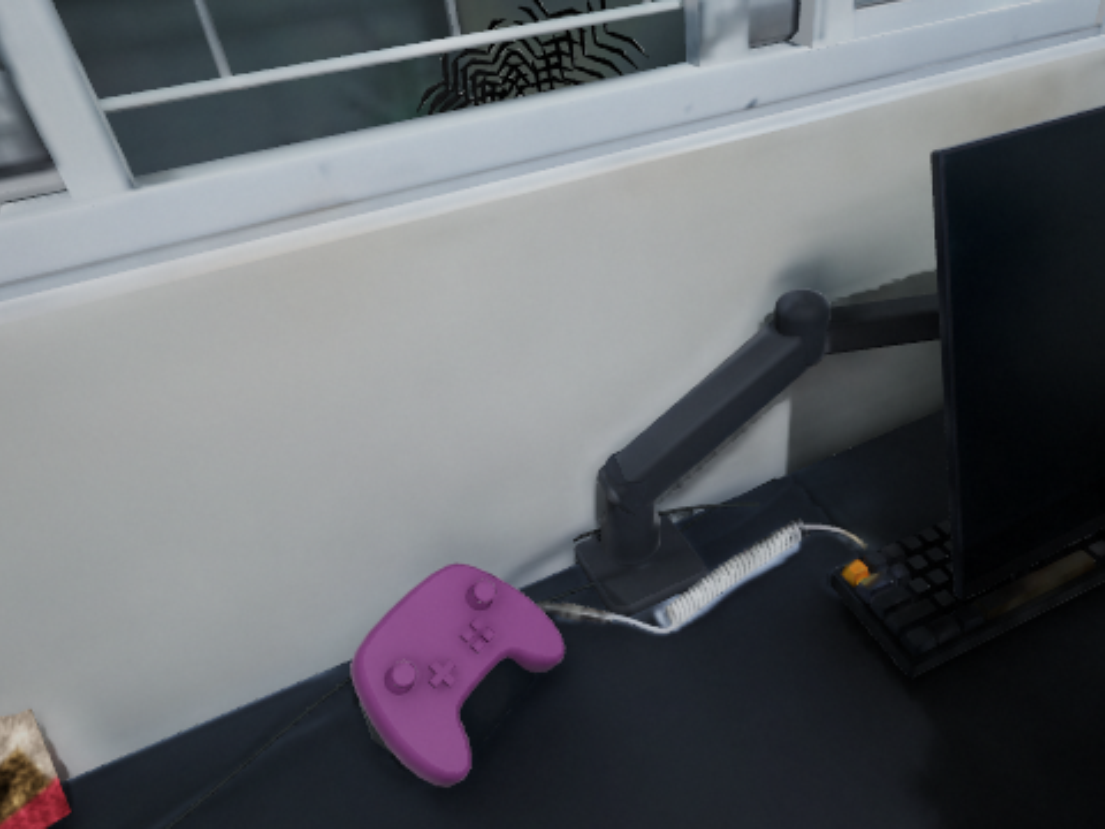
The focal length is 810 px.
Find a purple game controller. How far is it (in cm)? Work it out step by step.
Pixel: (477, 611)
Edge pixels: (384, 743), (513, 587)
Apparent span = √((513 − 384)² + (743 − 587)²) = 202 px
Real span ≈ 13.9 cm
Distance from the camera = focal length × real span ÷ apparent span = 810 × 13.9 ÷ 202 = 55.7 cm
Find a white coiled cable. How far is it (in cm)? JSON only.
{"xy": [724, 574], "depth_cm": 69.2}
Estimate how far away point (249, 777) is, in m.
0.590
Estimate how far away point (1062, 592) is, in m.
0.657
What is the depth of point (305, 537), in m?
0.593
